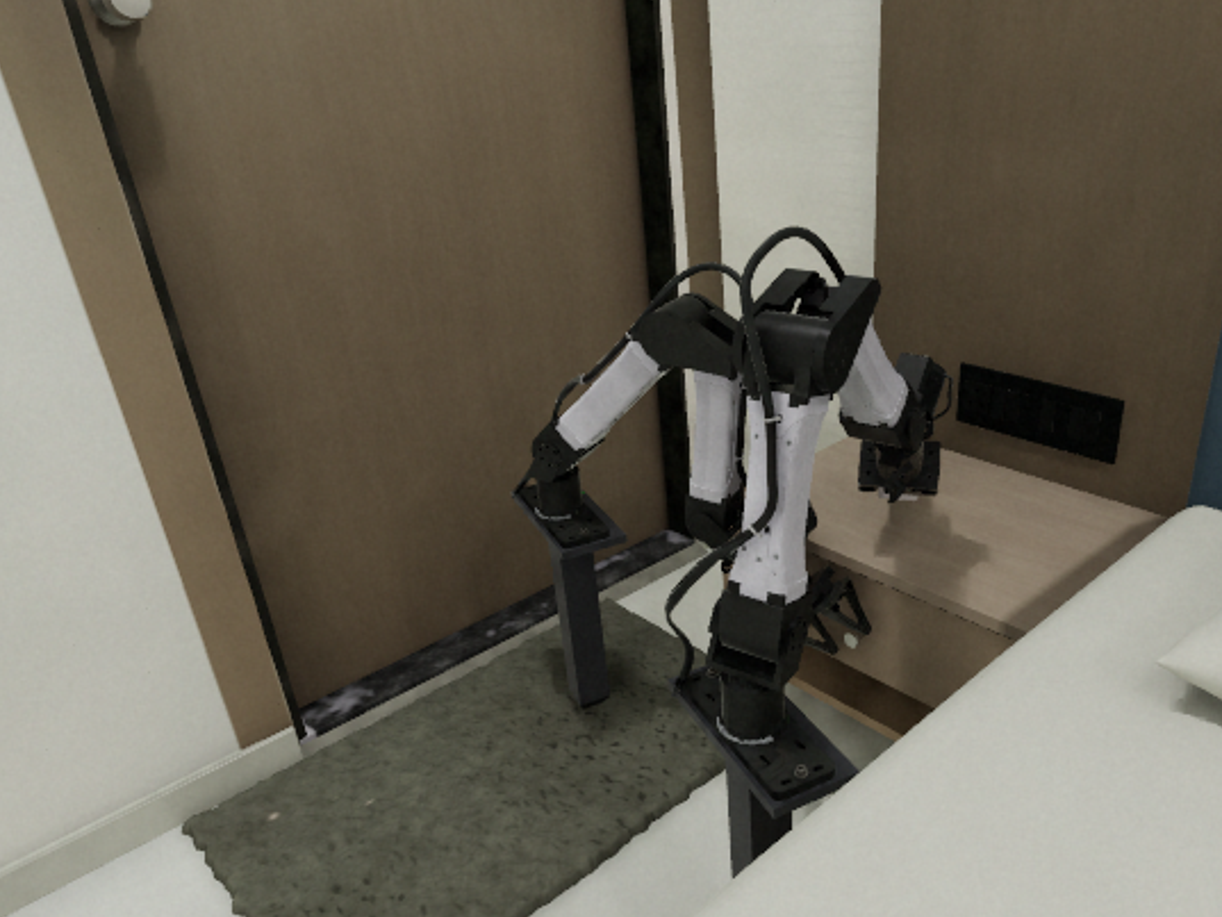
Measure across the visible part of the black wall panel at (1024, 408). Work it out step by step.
Actual span ≈ 25.5 cm
Edges: (958, 392), (1119, 432)
Apparent span = √((1119 − 958)² + (432 − 392)²) = 166 px
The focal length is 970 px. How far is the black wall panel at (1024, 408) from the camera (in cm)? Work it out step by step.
Distance from the camera = focal length × actual span / apparent span = 970 × 25.5 / 166 = 149.0 cm
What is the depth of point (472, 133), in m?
1.47
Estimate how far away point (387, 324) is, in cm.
146.5
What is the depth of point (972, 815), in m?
0.75
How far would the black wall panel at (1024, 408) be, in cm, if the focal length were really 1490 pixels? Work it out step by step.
Distance from the camera = focal length × actual span / apparent span = 1490 × 25.5 / 166 = 228.9 cm
